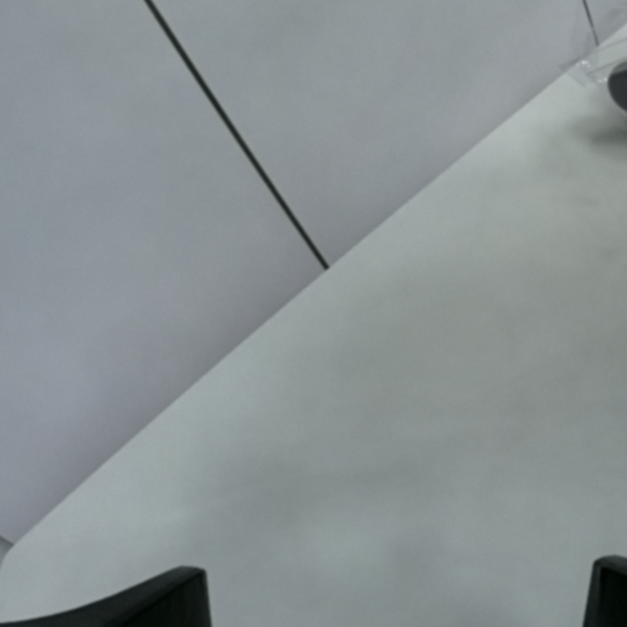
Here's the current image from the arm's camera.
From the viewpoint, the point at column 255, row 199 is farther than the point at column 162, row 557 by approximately 3.6 inches.
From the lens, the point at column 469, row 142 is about 16.6 inches away.
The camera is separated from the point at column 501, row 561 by 7.1 inches.
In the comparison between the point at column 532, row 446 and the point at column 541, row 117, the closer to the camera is the point at column 532, row 446.
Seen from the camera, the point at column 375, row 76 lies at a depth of 14.2 inches.
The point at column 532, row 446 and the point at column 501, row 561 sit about 2.2 inches from each other.
